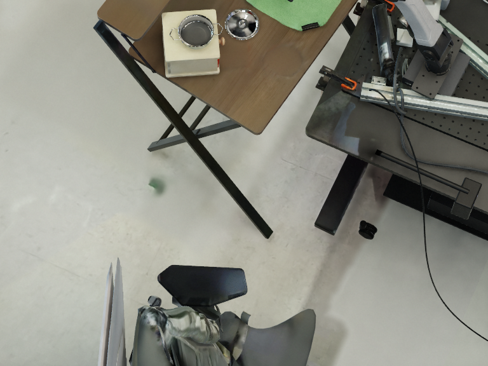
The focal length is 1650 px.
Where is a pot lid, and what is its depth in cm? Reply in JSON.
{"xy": [240, 18], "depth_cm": 463.7}
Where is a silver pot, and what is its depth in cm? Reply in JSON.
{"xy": [199, 25], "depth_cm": 451.1}
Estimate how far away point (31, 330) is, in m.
5.064
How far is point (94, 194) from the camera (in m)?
5.219
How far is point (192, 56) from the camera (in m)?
4.478
